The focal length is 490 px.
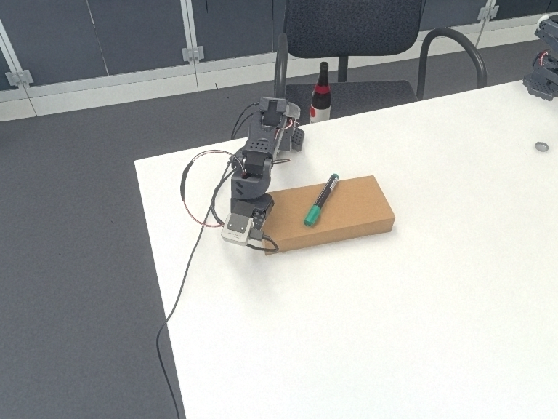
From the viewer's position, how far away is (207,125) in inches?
92.30

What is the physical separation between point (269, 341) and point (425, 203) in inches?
17.27

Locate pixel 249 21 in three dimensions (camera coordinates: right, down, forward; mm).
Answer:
(-138, -883, 2324)

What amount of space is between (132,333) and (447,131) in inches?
45.53

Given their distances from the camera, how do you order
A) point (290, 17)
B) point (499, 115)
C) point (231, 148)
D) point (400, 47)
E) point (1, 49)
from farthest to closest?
point (1, 49), point (400, 47), point (290, 17), point (499, 115), point (231, 148)

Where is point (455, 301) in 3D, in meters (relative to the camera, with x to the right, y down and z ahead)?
(0.307, 0.159, 0.858)

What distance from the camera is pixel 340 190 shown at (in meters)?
0.97

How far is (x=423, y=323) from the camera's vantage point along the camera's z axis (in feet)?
2.72

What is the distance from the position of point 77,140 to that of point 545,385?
6.884 feet

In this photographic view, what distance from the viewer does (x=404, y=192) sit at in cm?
103.1

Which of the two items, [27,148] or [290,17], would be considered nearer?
[290,17]

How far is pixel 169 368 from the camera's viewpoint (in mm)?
1549

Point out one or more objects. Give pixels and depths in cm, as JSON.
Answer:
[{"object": "marker", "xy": [320, 202], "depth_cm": 92.6}, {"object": "bottle", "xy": [320, 113], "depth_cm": 143.9}]

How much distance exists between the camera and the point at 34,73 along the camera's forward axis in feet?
7.30

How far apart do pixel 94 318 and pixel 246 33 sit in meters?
1.47

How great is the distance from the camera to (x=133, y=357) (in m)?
1.57

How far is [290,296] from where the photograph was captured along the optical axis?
86.2 cm

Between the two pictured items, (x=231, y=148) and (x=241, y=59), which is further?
(x=241, y=59)
